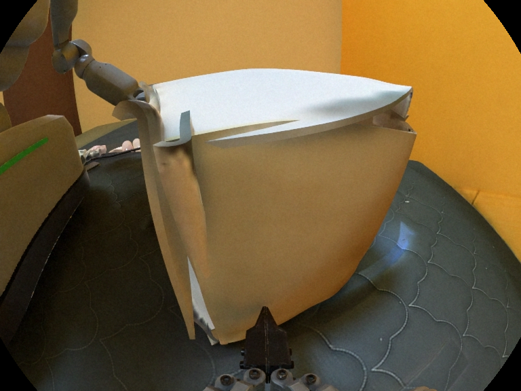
To aim at the spot at (55, 163), where should the TCP go, across and up or down, in mm? Reply in plain English. -> The move is 400 mm left and 128 mm up.
tcp to the spot at (57, 171) along the approach axis, how far
Answer in mm. Reply in plain English. -> 133 mm more.
Give the lateral move that would center the gripper on the spot at (380, 122). Answer in mm. Reply in plain English. -> Something like 112 mm right.
